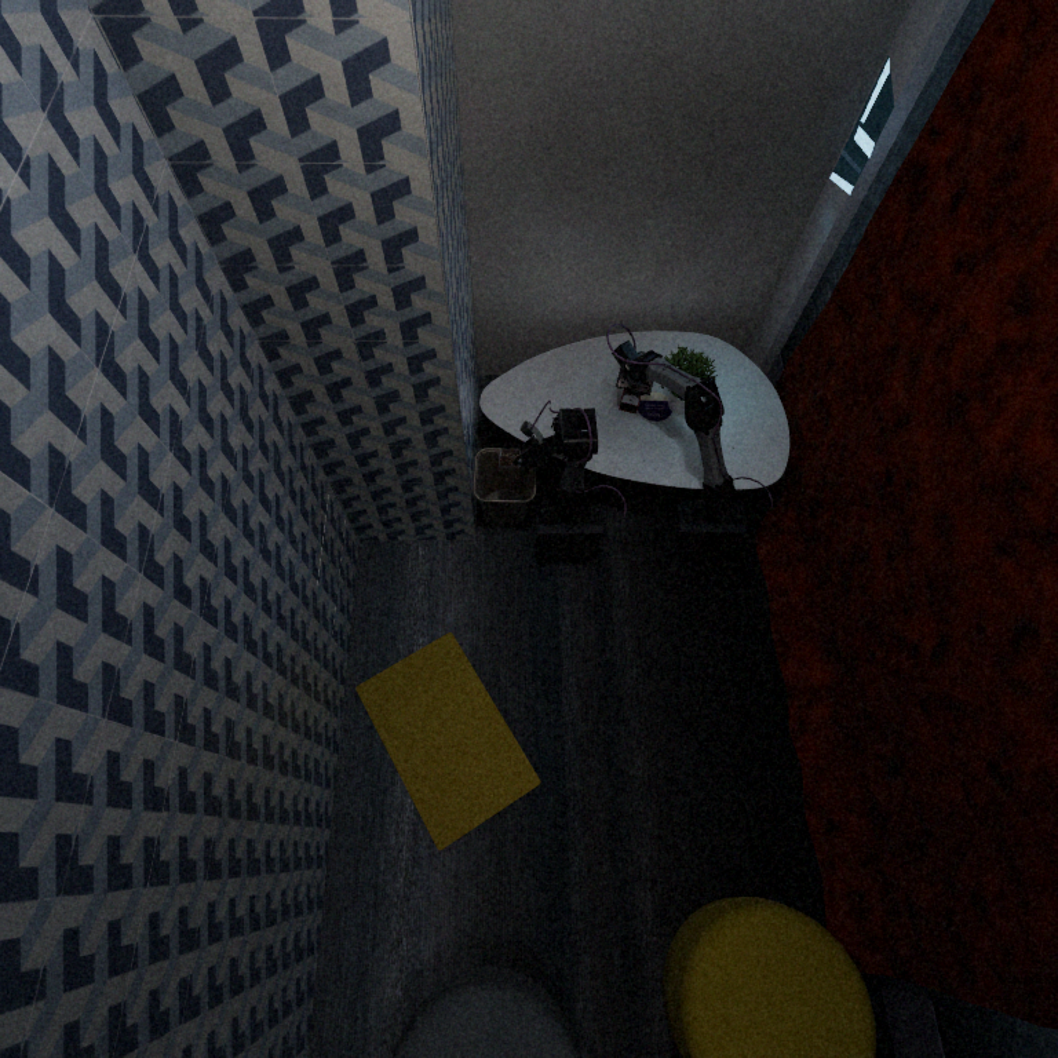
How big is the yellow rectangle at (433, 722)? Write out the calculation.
True size ~ 56.4 cm
Edge pixels: (398, 662), (490, 816)
Size in the image = sqrt((490 - 398)**2 + (816 - 662)**2) = 179 px
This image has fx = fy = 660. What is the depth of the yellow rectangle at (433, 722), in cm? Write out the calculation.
Distance from the camera = focal length * true size / size in the image = 660 * 56.4 / 179 = 208.0 cm
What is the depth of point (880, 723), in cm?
177.4
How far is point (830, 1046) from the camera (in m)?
1.53
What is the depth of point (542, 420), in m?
2.28
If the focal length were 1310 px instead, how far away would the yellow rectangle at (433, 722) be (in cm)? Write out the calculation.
Distance from the camera = focal length * true size / size in the image = 1310 * 56.4 / 179 = 412.8 cm
